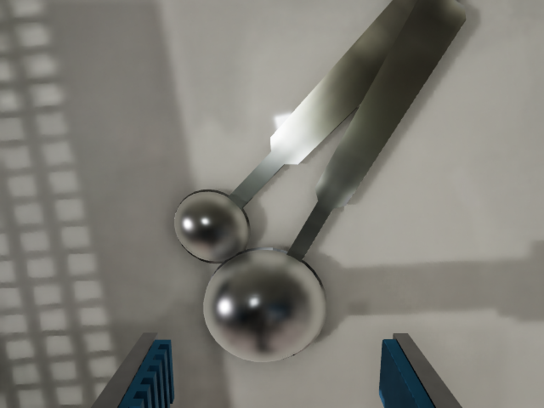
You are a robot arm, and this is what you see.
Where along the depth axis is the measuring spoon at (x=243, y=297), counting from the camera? 4.4 inches
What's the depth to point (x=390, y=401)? 3.4 inches
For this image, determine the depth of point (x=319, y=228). 4.9 inches
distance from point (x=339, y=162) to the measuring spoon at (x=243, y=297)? 2.0 inches
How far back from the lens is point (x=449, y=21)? 4.5 inches
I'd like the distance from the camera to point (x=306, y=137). 4.8 inches
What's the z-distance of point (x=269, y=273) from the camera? 4.5 inches
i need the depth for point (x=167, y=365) 3.6 inches
